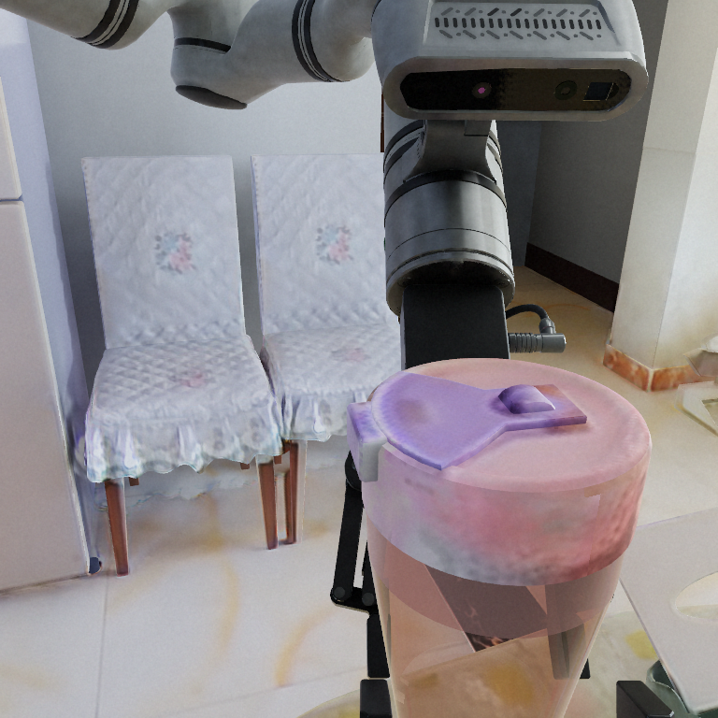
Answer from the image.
I'd like to know the distance between the spot at pixel (x=115, y=622) and the spot at pixel (x=353, y=40). I need it in meters.
1.51m
Along the viewing direction, how far away is the spot at pixel (x=18, y=710)? I need it in meters.
1.31m
What's the depth to the spot at pixel (x=179, y=234)? I need it in meters.
1.81m
Looking at this photo, what's the depth of the spot at pixel (x=159, y=262)? I need it in meters.
1.81m
